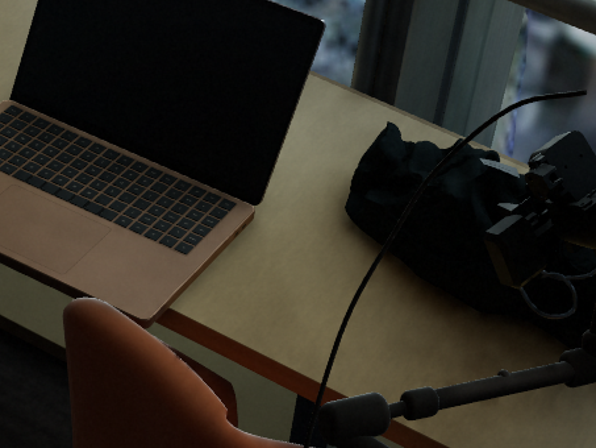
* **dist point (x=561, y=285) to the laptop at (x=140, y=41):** 1.7 feet
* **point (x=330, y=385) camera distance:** 5.1 feet
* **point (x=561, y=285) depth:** 5.3 feet
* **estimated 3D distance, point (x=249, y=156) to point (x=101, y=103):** 0.6 feet
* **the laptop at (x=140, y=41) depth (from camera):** 5.7 feet
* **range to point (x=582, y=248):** 5.2 feet
